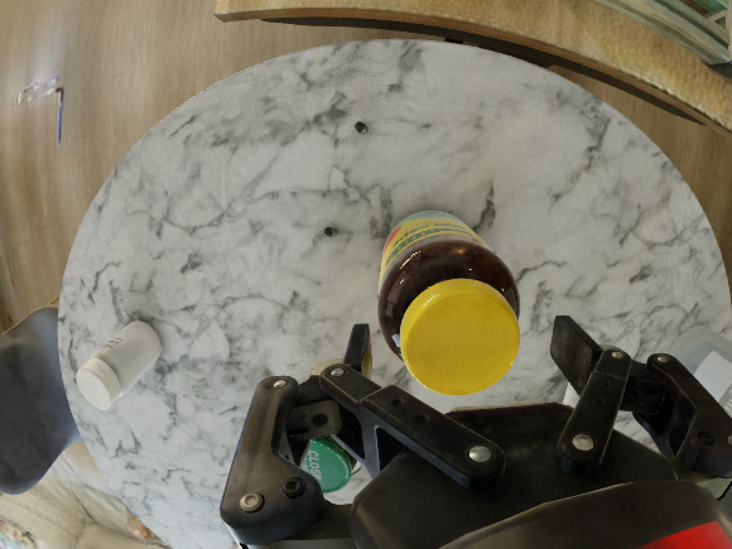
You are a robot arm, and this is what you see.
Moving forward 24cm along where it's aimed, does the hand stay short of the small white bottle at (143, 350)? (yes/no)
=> No.
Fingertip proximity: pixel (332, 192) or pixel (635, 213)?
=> pixel (332, 192)
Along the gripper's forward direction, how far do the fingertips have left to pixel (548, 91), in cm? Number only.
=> 14.3
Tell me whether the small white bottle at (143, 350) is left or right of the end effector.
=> left
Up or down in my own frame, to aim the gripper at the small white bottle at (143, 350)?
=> down
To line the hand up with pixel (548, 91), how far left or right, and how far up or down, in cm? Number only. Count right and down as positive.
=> +9.8, -14.7
